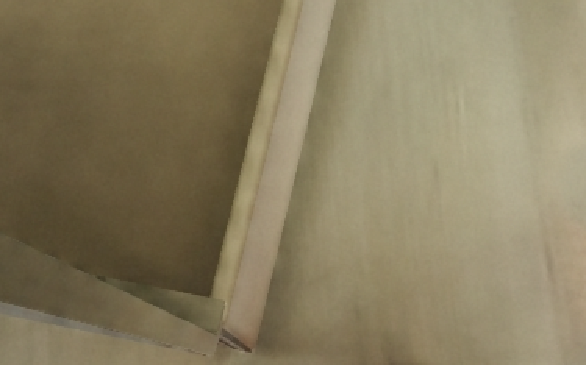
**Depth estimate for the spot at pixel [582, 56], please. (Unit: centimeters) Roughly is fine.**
21 cm

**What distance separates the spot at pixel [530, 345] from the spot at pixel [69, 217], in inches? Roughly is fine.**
5 in

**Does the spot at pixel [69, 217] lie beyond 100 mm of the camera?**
Yes

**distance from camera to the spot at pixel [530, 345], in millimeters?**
187 mm

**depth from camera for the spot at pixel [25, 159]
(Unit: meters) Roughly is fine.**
0.20 m

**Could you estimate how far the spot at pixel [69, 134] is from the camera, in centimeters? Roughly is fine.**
20 cm

